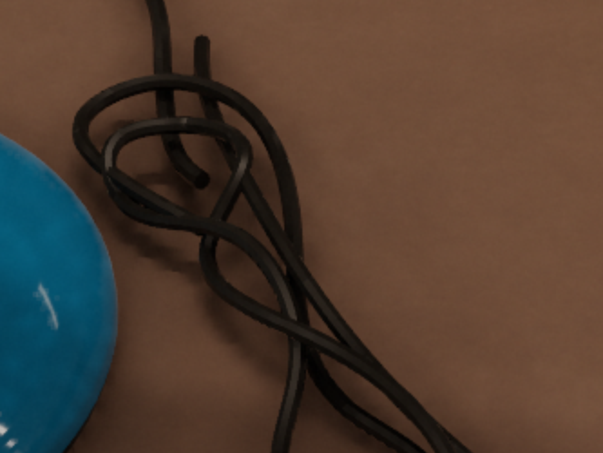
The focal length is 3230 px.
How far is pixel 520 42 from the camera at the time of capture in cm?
70.1

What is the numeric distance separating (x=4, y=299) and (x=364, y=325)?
73mm

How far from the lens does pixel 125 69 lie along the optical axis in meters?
0.707

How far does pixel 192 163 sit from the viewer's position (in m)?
0.667

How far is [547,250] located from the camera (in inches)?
25.62

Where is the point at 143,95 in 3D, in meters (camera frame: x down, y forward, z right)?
(-0.028, 0.700, -0.034)

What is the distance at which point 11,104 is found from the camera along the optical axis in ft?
2.304

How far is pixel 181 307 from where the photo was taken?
2.128 feet

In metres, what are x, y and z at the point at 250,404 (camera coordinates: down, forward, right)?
(0.035, 0.626, -0.010)

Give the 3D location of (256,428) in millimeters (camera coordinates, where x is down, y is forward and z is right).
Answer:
(39, 621, -9)

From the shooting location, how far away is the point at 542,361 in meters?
0.627

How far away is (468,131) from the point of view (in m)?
0.681

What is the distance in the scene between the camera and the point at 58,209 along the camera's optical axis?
64.7 centimetres
